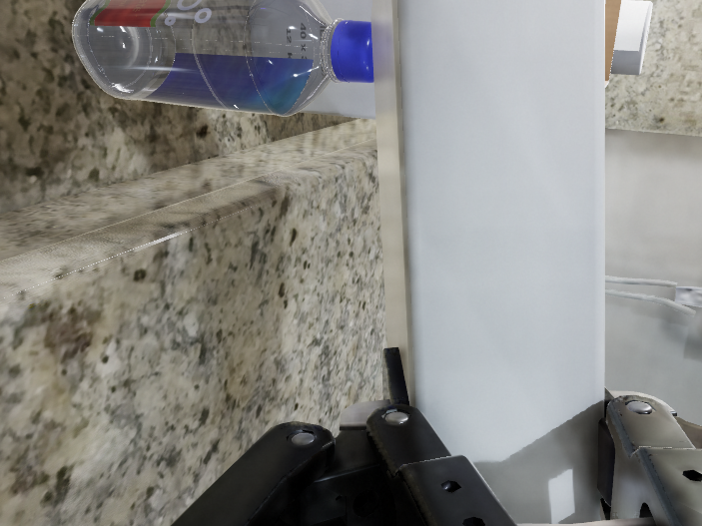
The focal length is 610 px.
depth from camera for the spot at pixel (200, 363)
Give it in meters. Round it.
0.33 meters from the camera.
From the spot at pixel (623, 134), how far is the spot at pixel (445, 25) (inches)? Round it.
It's about 41 inches.
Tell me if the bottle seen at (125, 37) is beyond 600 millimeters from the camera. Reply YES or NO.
NO
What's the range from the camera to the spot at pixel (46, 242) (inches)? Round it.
12 inches from the camera.
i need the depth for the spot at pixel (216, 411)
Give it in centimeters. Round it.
Looks like 35 centimeters.
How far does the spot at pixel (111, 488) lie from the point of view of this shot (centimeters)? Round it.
It's about 28 centimeters away.
